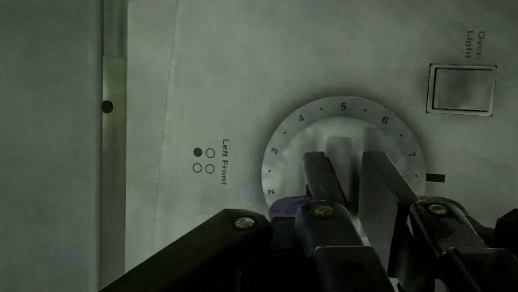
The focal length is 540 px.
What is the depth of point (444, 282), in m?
0.103
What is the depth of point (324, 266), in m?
0.095
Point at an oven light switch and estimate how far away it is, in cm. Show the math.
Position in the image: (469, 82)
Edges: (435, 88), (490, 90)
Apparent size = √((490 - 435)² + (90 - 88)²) = 55 px
Physical size ≈ 1.7 cm
Distance from the camera = focal length × physical size / apparent size = 540 × 1.7 / 55 = 16.7 cm
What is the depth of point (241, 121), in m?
0.198
